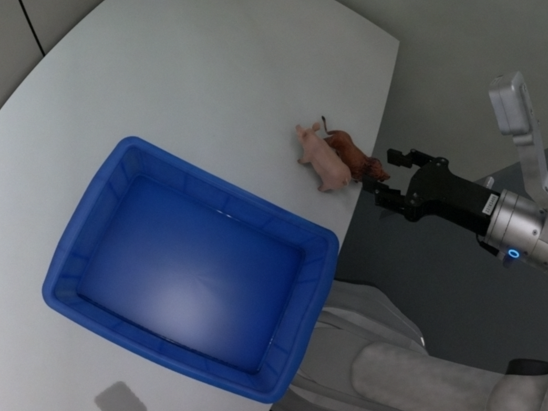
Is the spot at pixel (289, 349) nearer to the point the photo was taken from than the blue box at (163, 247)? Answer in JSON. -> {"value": true}
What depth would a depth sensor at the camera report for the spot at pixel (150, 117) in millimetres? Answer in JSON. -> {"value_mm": 356}
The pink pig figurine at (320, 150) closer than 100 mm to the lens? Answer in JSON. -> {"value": false}
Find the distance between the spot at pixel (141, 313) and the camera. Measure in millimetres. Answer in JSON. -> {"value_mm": 295}
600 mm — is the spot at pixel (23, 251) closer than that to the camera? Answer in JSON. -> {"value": true}
